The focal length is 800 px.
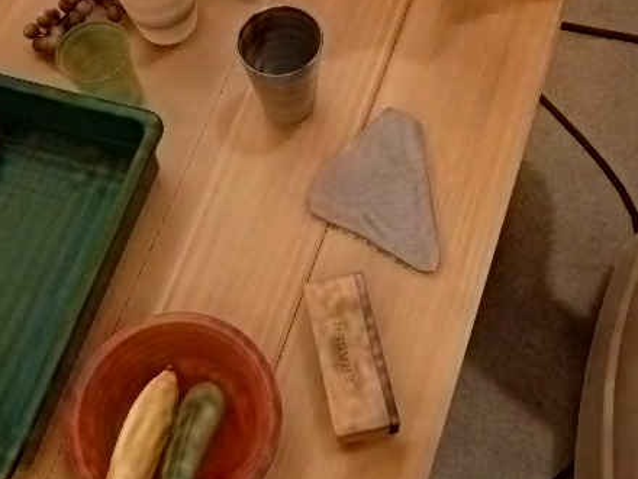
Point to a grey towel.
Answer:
[399, 202]

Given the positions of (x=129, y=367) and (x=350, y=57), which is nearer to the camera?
(x=129, y=367)

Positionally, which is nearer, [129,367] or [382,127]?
[129,367]

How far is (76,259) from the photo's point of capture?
716 millimetres

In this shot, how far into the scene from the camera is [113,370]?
24.77 inches

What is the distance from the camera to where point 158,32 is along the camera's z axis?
0.782m

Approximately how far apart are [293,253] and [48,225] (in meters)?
0.233

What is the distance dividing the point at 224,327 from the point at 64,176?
249 millimetres

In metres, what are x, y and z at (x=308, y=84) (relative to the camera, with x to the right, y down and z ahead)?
(-0.010, -0.136, 0.703)

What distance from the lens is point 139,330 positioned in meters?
0.627

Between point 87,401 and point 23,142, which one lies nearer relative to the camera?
point 87,401

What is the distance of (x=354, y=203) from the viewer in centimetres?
72.0

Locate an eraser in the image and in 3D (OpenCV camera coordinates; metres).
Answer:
(358, 382), at (0.031, 0.111, 0.623)

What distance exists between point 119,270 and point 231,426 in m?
0.179

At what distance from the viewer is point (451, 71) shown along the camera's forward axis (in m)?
0.779

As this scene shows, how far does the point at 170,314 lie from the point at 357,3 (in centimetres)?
38.8

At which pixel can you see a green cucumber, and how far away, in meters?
[196, 418], 0.602 meters

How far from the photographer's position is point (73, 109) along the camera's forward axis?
2.307 feet

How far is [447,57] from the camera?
786 mm

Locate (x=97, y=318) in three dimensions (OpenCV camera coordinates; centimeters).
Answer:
(-19.7, 7.0, 69.7)
